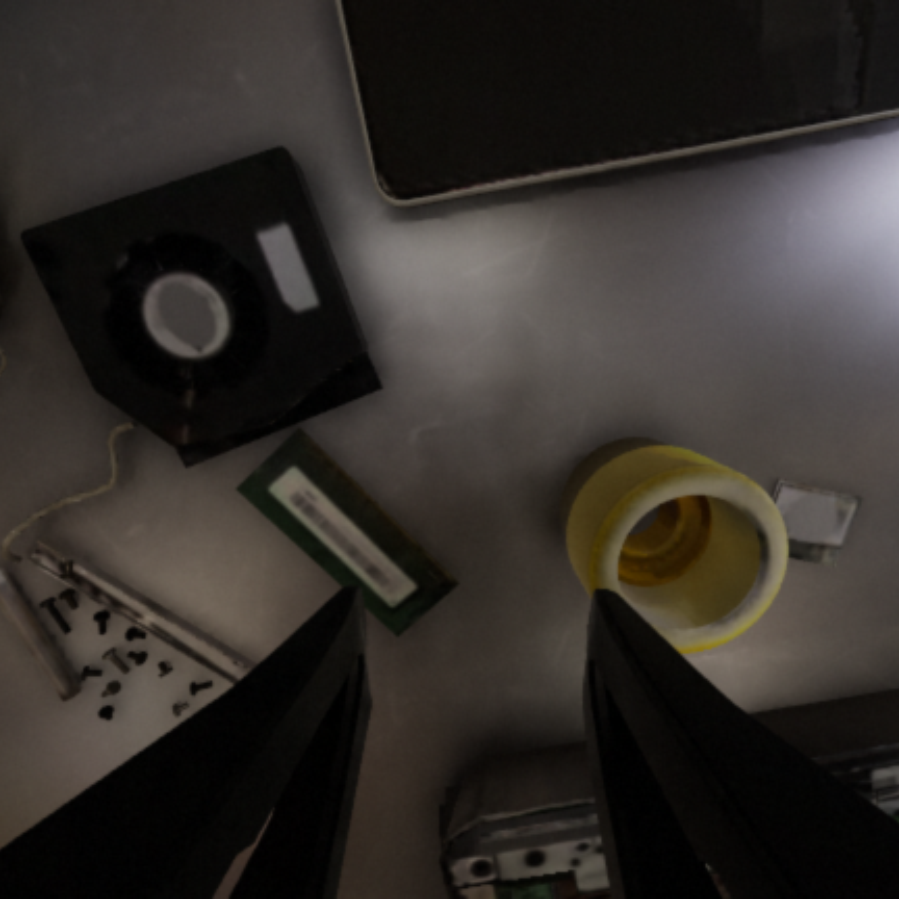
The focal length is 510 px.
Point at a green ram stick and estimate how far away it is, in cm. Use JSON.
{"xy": [296, 479], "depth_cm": 15.2}
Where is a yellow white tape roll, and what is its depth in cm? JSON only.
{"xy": [594, 548], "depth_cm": 12.0}
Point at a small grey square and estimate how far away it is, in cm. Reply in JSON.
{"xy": [804, 515], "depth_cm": 16.1}
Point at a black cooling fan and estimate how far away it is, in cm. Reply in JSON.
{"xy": [196, 361], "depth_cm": 13.3}
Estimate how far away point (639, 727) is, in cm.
6.5
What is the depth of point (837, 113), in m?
0.126
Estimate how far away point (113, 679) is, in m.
0.166
